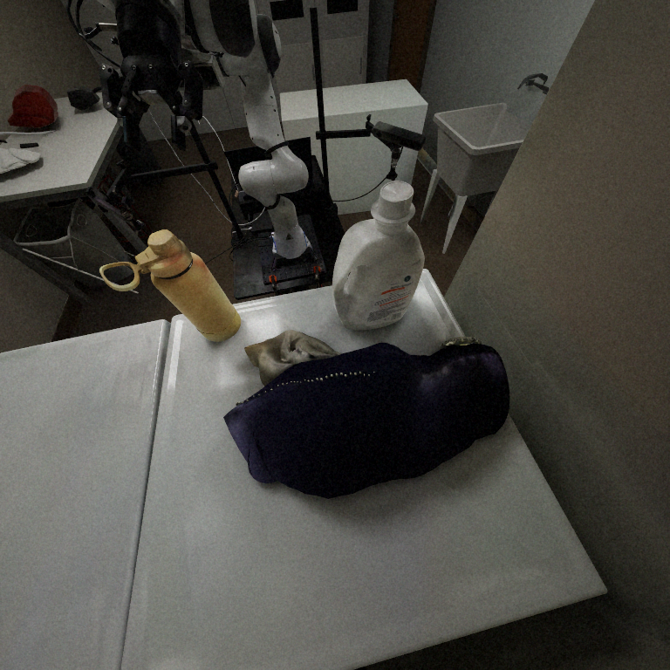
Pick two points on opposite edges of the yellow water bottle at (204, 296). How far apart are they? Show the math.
Actual size ≈ 8.7 cm
Edge pixels: (181, 312), (219, 286)
Size in pixels = sqrt((219 - 181)^2 + (312 - 286)^2) = 46 px
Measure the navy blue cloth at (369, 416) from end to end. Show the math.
Actual size ≈ 46.3 cm
Edge pixels: (239, 449), (508, 382)
Size in pixels = sqrt((508 - 239)^2 + (449 - 382)^2) = 277 px
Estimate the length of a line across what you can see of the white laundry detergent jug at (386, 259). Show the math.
Actual size ≈ 16.2 cm
Edge pixels: (334, 268), (423, 253)
Size in pixels = sqrt((423 - 334)^2 + (268 - 253)^2) = 90 px
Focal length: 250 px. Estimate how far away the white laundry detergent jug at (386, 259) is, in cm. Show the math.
Distance = focal length * actual size / size in pixels = 250 * 16.2 / 90 = 45.0 cm
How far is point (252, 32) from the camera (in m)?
0.442
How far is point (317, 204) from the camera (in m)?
1.469
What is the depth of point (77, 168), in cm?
151.9
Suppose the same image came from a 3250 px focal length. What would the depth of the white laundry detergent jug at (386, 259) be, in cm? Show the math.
Distance = focal length * actual size / size in pixels = 3250 * 16.2 / 90 = 585.0 cm
